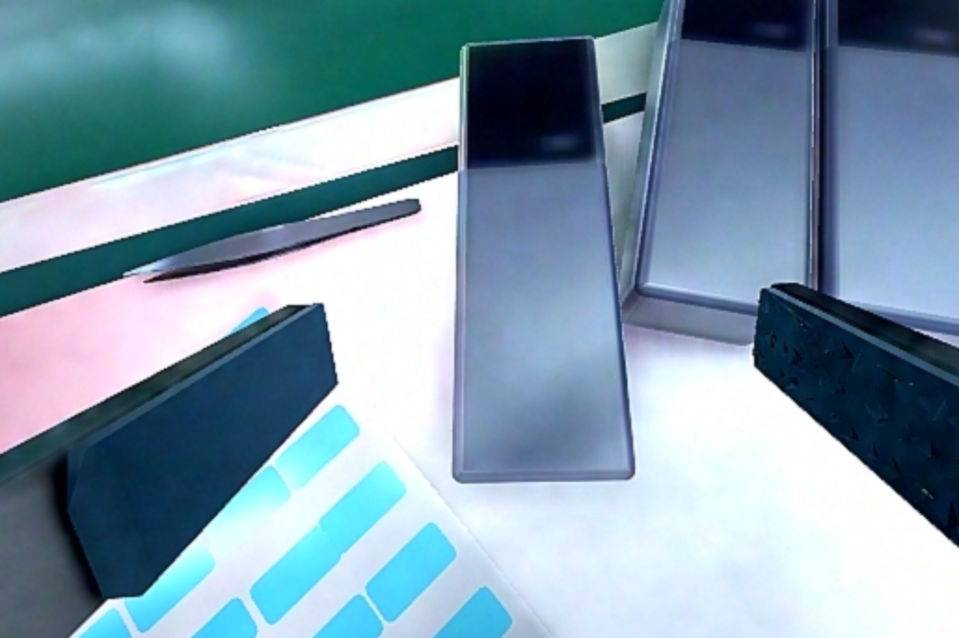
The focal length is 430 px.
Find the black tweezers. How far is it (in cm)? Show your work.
Position in the image: (321, 231)
Endpoints: (149, 273), (420, 205)
Apparent span = √((420 − 149)² + (273 − 205)²) = 279 px
True span ≈ 11.8 cm
Depth = focal length × true span ÷ apparent span = 430 × 11.8 ÷ 279 = 18.2 cm
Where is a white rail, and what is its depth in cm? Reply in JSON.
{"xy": [166, 196], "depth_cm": 20.9}
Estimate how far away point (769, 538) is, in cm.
15.0
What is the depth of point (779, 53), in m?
0.158
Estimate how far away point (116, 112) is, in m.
0.241
